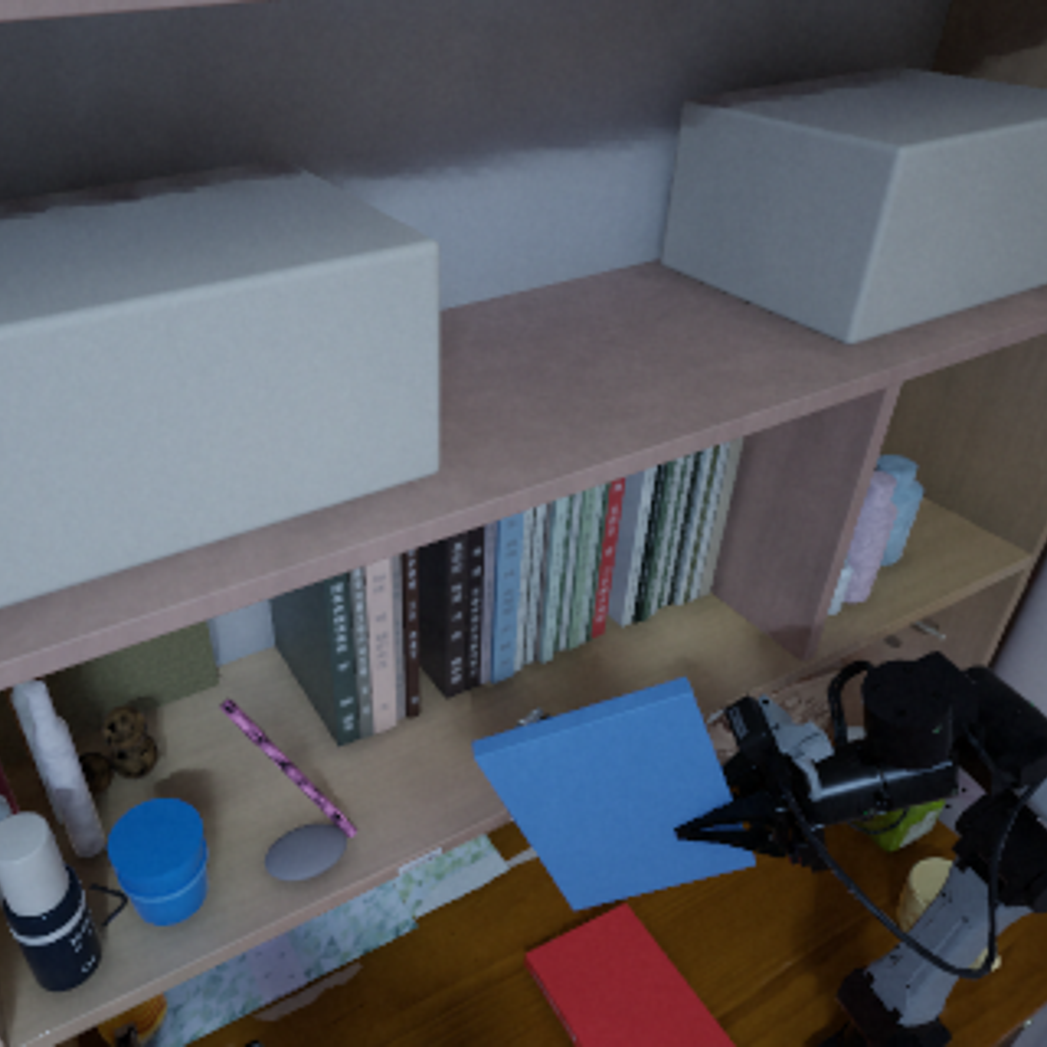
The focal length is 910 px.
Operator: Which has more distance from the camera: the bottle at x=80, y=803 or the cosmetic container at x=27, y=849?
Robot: The bottle
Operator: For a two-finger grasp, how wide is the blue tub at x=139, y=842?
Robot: 2.8 in
